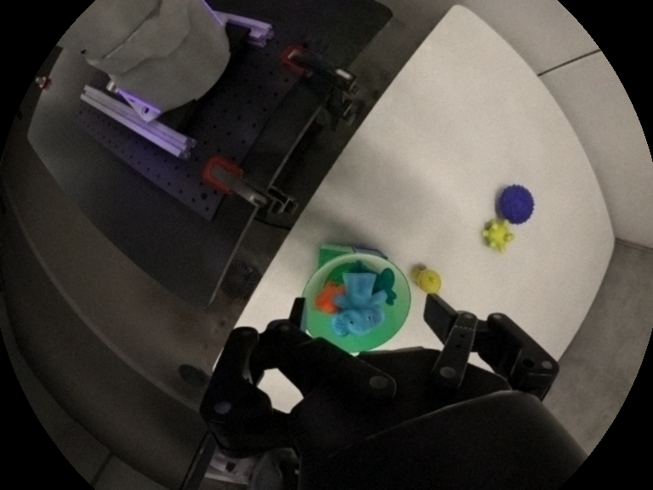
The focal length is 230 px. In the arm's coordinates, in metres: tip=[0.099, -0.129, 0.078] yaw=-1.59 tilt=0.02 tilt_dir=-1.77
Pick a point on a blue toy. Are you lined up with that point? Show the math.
Blue toy: pixel (354, 325)
Spot straight below the gripper: (344, 255)
Offset right in the image ≈ 0.011 m
Offset up in the image ≈ -0.087 m
Image right, in the arm's axes = (cos(yaw), sin(yaw)) = (cos(-1.59), sin(-1.59)) = (-0.019, -1.000)
Image up, in the arm's axes = (-sin(yaw), cos(yaw)) = (1.000, -0.019)
Move = offset right × image right + offset up × image up = 0.011 × (-0.019, -1.000) + (-0.087) × (1.000, -0.019) = (-0.087, -0.009) m
Goal = tip + move = (0.099, -0.129) + (-0.087, -0.009) = (0.012, -0.138) m
Distance to move = √((-0.087)² + (-0.009)²) = 0.087 m
Lined up (within 0.02 m)? 0.087 ≥ 0.02, so no
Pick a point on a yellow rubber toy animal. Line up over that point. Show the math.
Yellow rubber toy animal: pixel (428, 281)
Spot straight below the gripper: (344, 255)
Offset right in the image ≈ 0.150 m
Offset up in the image ≈ -0.060 m
Image right, in the arm's axes = (cos(yaw), sin(yaw)) = (cos(-1.59), sin(-1.59)) = (-0.019, -1.000)
Image up, in the arm's axes = (-sin(yaw), cos(yaw)) = (1.000, -0.019)
Move = offset right × image right + offset up × image up = 0.150 × (-0.019, -1.000) + (-0.060) × (1.000, -0.019) = (-0.063, -0.149) m
Goal = tip + move = (0.099, -0.129) + (-0.063, -0.149) = (0.036, -0.278) m
Distance to move = √((-0.063)² + (-0.149)²) = 0.162 m
Lined up already (within 0.02 m)? 0.162 ≥ 0.02, so no
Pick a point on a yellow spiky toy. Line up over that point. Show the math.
Yellow spiky toy: pixel (496, 232)
Spot straight below the gripper: (344, 255)
Offset right in the image ≈ 0.326 m
Offset up in the image ≈ 0.019 m
Image right, in the arm's axes = (cos(yaw), sin(yaw)) = (cos(-1.59), sin(-1.59)) = (-0.019, -1.000)
Image up, in the arm's axes = (-sin(yaw), cos(yaw)) = (1.000, -0.019)
Move = offset right × image right + offset up × image up = 0.326 × (-0.019, -1.000) + 0.019 × (1.000, -0.019) = (0.013, -0.326) m
Goal = tip + move = (0.099, -0.129) + (0.013, -0.326) = (0.112, -0.455) m
Distance to move = √(0.013² + (-0.326)²) = 0.326 m
Lined up already (within 0.02 m)? 0.326 ≥ 0.02, so no
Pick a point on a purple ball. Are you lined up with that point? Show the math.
Purple ball: pixel (521, 202)
Spot straight below the gripper: (344, 255)
Offset right in the image ≈ 0.362 m
Offset up in the image ≈ 0.087 m
Image right, in the arm's axes = (cos(yaw), sin(yaw)) = (cos(-1.59), sin(-1.59)) = (-0.019, -1.000)
Image up, in the arm's axes = (-sin(yaw), cos(yaw)) = (1.000, -0.019)
Move = offset right × image right + offset up × image up = 0.362 × (-0.019, -1.000) + 0.087 × (1.000, -0.019) = (0.080, -0.364) m
Goal = tip + move = (0.099, -0.129) + (0.080, -0.364) = (0.179, -0.493) m
Distance to move = √(0.080² + (-0.364)²) = 0.373 m
Lined up (within 0.02 m)? 0.373 ≥ 0.02, so no
